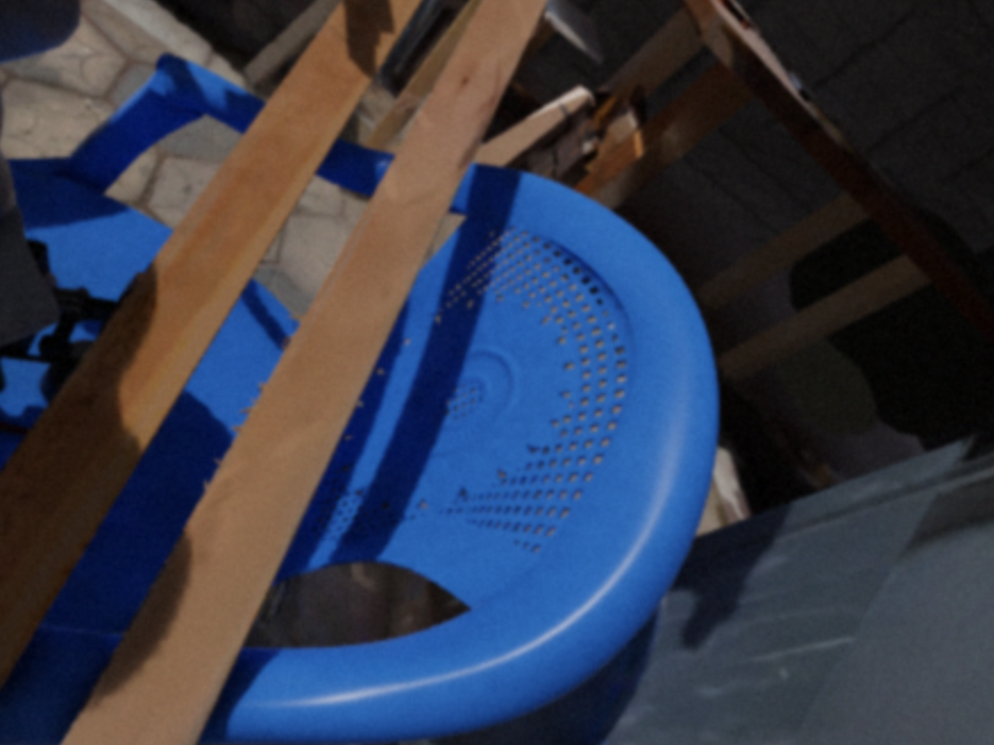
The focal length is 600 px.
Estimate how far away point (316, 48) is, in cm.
45.4
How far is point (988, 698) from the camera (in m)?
0.309
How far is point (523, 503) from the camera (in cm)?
43.9
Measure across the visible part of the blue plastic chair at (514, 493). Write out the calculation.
Actual span ≈ 41.8 cm
Endpoints: (397, 742), (638, 231)
Apparent span = √((638 - 397)² + (742 - 231)²) = 565 px
